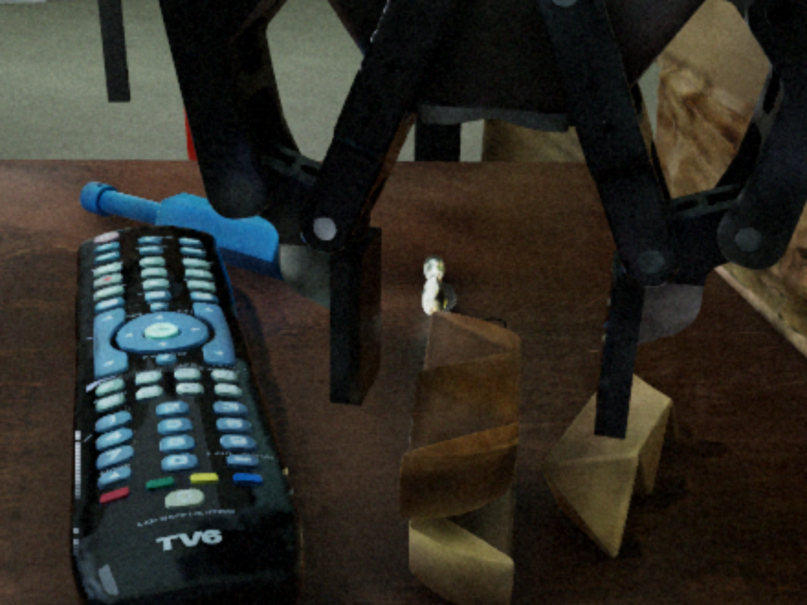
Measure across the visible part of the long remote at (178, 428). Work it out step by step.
True size ≈ 4.8 cm
Edges: (73, 446), (269, 413)
Apparent size = √((269 - 73)² + (446 - 413)²) = 199 px
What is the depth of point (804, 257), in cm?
36.5
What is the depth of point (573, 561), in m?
0.264
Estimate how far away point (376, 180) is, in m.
0.224
